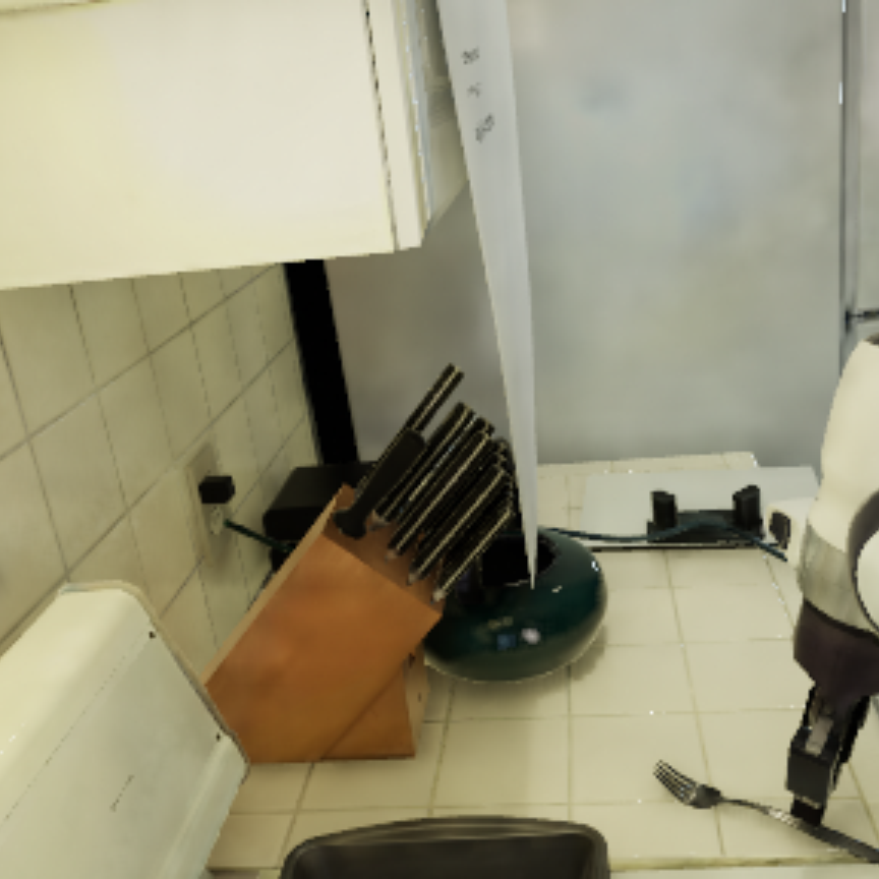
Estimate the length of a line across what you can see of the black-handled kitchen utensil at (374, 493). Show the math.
Physical size: about 10.5 cm
Edges: (341, 533), (423, 437)
Size in pixels = sqrt((423 - 341)^2 + (533 - 437)^2) = 126 px
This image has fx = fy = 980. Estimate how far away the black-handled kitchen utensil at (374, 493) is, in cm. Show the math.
Depth = focal length * physical size / size in pixels = 980 * 10.5 / 126 = 81.7 cm
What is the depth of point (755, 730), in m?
0.830
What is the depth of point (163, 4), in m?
0.530
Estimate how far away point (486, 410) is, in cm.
141.6
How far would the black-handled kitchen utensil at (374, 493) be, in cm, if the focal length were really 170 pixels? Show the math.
Depth = focal length * physical size / size in pixels = 170 * 10.5 / 126 = 14.2 cm
